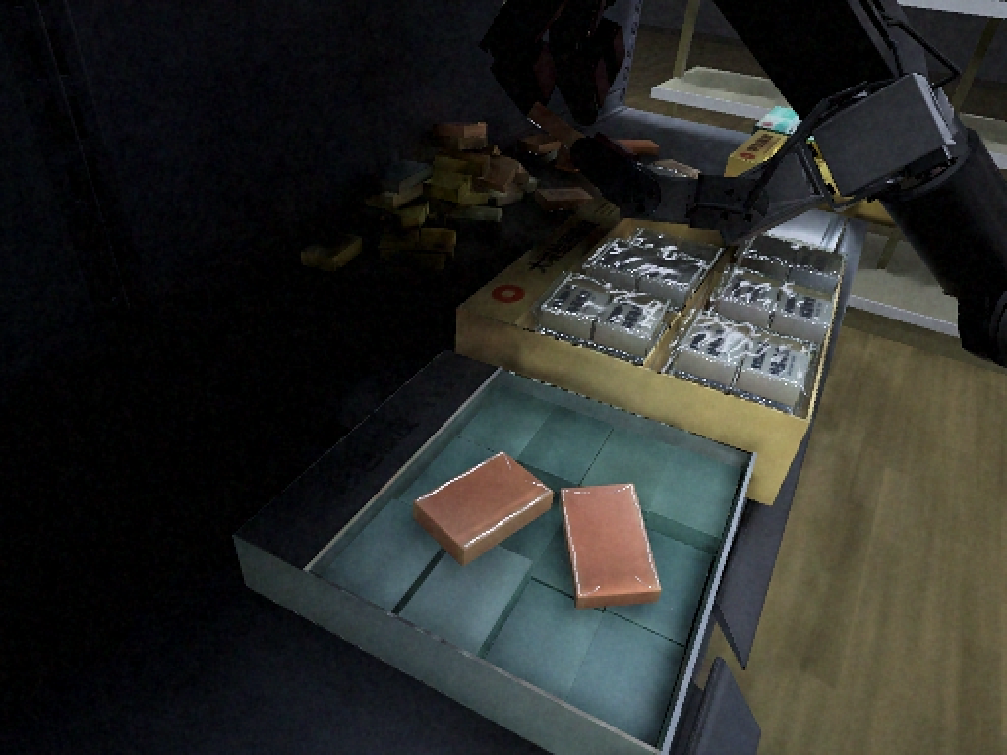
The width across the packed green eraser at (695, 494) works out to 1.0 inches.
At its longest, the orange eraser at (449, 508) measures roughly 1.7 inches.
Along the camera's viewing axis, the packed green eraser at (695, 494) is 9.7 inches out.
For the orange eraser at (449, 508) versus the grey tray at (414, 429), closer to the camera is the orange eraser.
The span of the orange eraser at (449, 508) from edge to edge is 1.1 inches.
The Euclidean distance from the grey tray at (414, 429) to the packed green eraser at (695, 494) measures 4.3 inches.
